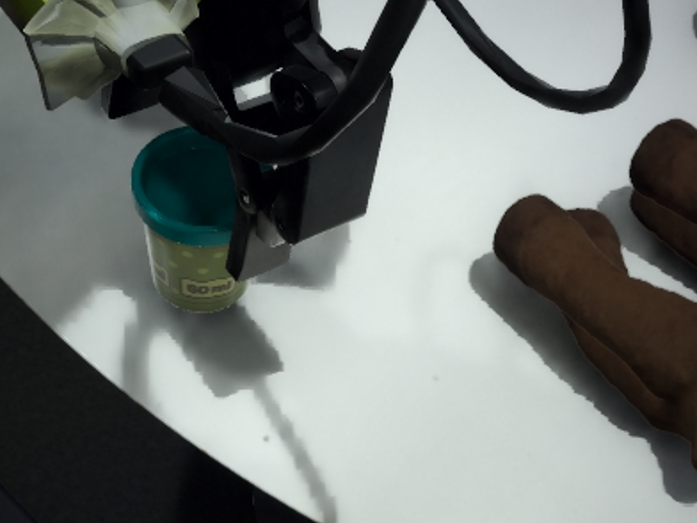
From the camera, how far is the spot at pixel (248, 182) (centimeters)? Answer in a sentence.

The camera depth at the spot at pixel (248, 182) is 44.2 centimetres.

Checking: how far is the spot at pixel (370, 148) from the spot at pixel (102, 511) (centimeters)? Answer in a sentence.

The distance from the spot at pixel (370, 148) to the spot at pixel (102, 511) is 94.1 centimetres.

The spot at pixel (121, 31) and the spot at pixel (368, 77): distance (centimeters)? Answer in a sentence.

Measured point to point, the spot at pixel (121, 31) and the spot at pixel (368, 77) are 7.6 centimetres apart.

what is distance of the spot at pixel (168, 433) to the camera
Use centimeters. Tell me briefly.

The depth of the spot at pixel (168, 433) is 135.8 centimetres.

Of the spot at pixel (370, 148) and the spot at pixel (102, 511), which lies nearer to the camera? Answer in a sentence.

Between the spot at pixel (102, 511) and the spot at pixel (370, 148), the nearer to the camera turns out to be the spot at pixel (370, 148).

Is the separation between the spot at pixel (368, 77) and the camera under 30 centimetres?

Yes

